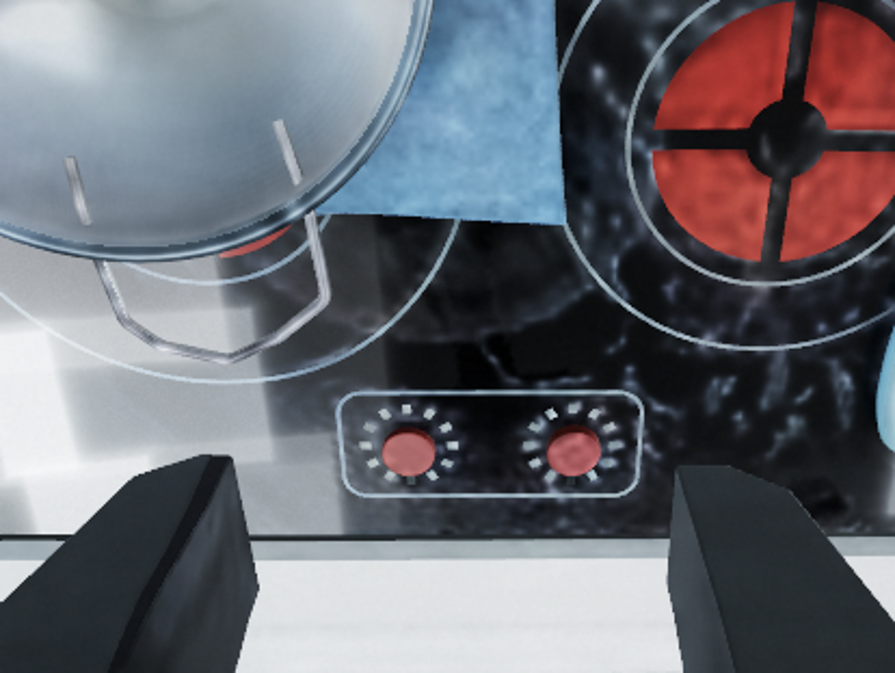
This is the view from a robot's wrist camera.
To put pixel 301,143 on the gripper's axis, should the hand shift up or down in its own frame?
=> up
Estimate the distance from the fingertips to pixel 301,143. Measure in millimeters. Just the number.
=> 74
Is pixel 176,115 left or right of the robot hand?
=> left
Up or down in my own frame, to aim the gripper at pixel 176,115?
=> up
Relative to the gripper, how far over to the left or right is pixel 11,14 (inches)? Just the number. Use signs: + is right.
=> -3.1
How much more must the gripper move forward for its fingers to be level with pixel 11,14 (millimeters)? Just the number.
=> 72
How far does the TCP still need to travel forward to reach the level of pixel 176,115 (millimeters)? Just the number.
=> 70
